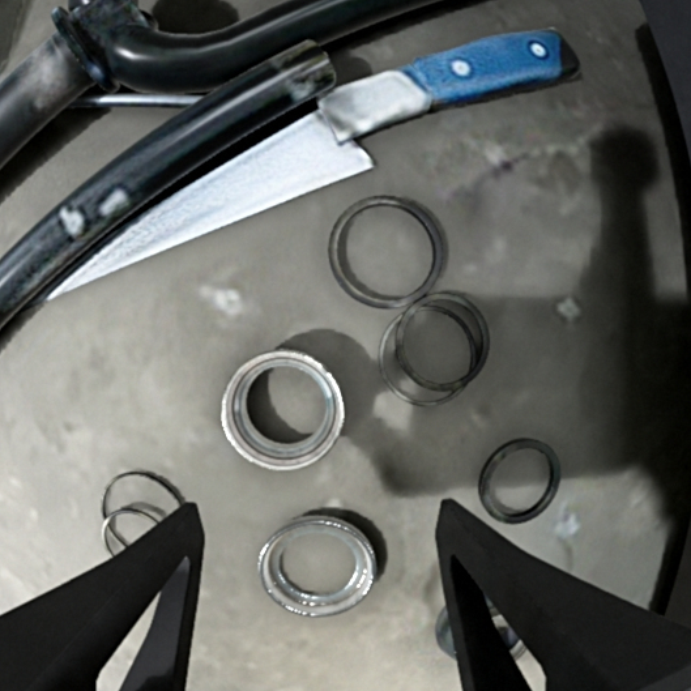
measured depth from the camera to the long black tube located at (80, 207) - 127mm
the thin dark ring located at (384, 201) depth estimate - 154mm
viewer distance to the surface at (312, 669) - 162mm
